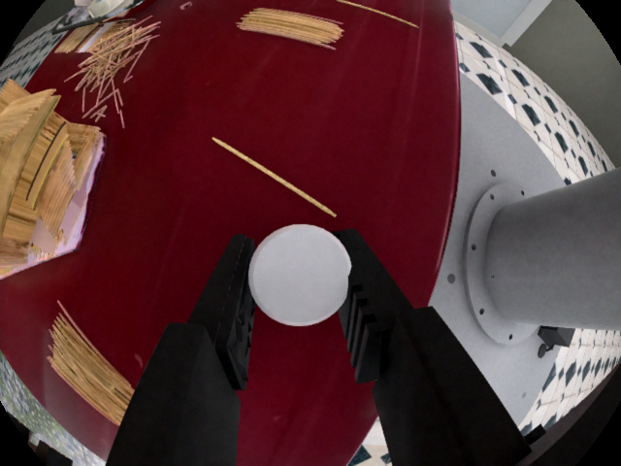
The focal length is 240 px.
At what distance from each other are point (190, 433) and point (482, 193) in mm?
383

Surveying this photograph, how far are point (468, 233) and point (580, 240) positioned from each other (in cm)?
15.3

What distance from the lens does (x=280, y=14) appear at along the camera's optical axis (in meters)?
0.109

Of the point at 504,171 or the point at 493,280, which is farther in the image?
the point at 504,171

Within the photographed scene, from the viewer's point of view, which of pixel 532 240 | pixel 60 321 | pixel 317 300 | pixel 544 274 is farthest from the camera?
pixel 532 240

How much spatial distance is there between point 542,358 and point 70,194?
0.618 m

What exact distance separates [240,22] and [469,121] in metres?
0.367

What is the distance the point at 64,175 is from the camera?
0.064 metres

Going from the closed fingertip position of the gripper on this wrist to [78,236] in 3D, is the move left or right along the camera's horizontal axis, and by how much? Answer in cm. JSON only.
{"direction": "left", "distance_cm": 10.9}

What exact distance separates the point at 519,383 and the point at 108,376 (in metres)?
0.522

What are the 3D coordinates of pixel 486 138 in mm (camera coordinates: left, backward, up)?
(-290, -306, 156)

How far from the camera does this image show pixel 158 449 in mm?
13

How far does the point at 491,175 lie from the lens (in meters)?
0.295

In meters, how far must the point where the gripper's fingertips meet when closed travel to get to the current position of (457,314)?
0.287

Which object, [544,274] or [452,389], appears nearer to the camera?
[452,389]

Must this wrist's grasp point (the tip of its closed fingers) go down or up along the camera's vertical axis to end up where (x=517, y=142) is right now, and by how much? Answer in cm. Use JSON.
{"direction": "up", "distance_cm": 17.6}

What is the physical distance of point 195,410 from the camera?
2.1cm

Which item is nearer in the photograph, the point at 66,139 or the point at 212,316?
the point at 212,316

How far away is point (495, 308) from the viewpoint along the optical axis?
25.3 cm

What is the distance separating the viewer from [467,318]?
0.851 ft

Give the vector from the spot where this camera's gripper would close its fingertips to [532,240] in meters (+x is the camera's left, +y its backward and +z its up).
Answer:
(-0.245, -0.117, -0.001)

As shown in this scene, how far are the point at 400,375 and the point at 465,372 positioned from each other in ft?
0.036

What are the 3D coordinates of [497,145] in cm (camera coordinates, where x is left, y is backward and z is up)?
(-31.5, -30.7, 14.8)

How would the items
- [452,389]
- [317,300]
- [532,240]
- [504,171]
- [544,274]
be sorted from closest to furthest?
[452,389] → [317,300] → [544,274] → [532,240] → [504,171]

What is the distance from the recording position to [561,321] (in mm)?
151

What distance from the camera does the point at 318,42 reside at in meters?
0.106

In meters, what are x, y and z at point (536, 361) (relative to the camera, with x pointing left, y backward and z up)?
(-0.402, -0.255, -0.229)
